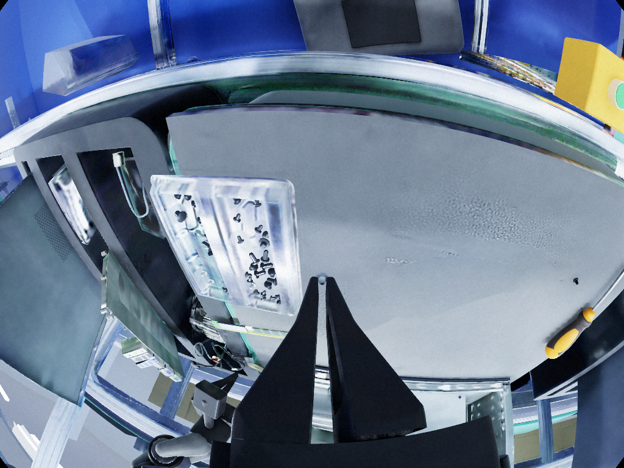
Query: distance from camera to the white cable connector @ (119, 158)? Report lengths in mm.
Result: The depth is 194 mm.
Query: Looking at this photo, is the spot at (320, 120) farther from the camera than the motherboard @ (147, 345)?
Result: No
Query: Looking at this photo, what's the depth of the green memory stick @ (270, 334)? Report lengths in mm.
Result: Looks like 306 mm.
